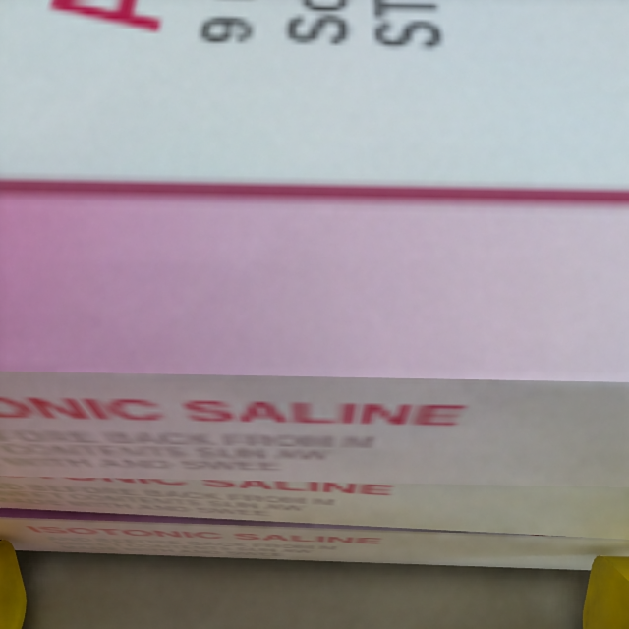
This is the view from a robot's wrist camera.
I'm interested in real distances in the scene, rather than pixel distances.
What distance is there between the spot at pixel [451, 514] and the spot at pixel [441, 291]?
Approximately 3.9 centimeters.
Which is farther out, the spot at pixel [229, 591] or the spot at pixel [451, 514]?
The spot at pixel [229, 591].
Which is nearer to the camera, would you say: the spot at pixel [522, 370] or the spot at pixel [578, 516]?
The spot at pixel [522, 370].
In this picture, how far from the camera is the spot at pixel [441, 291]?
Approximately 4.4 centimeters.
